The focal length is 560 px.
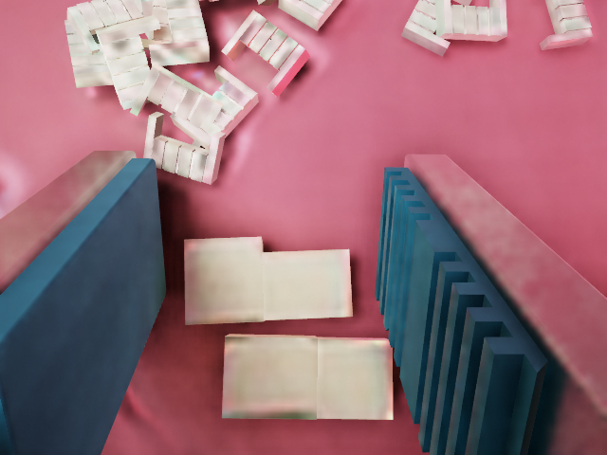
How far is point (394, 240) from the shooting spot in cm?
7.1

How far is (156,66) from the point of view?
0.082m

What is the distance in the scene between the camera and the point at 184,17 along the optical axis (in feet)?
0.277

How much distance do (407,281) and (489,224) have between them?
0.042 feet

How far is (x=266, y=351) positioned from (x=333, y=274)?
0.047ft

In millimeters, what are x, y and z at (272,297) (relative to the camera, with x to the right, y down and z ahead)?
(-4, 10, 80)

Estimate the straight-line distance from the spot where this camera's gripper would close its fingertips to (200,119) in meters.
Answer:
0.020

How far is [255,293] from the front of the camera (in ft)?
0.262

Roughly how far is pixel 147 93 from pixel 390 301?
4.6cm

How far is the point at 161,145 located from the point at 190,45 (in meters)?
0.015

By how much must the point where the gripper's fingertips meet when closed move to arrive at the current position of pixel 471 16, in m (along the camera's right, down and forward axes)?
(0.031, -0.034, 0.007)

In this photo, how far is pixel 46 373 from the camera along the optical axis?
42mm

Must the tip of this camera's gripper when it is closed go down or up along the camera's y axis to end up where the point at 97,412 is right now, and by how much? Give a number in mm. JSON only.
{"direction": "down", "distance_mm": 18}

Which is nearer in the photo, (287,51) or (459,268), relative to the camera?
(459,268)

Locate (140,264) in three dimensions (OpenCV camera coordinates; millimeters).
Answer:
(-20, 5, 70)

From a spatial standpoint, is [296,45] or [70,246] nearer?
[70,246]

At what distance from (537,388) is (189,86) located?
0.065 m

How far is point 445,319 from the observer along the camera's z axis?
50 millimetres

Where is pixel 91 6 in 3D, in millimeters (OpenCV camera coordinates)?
(-32, -34, 85)

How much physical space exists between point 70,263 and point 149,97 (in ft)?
0.139

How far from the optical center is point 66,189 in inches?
2.43

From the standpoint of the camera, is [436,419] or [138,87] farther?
[138,87]

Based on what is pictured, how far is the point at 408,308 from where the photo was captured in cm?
6.2

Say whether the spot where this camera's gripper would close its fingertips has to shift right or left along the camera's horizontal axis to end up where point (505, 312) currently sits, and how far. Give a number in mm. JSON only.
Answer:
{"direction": "right", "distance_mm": 20}

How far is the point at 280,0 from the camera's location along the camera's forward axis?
0.292ft
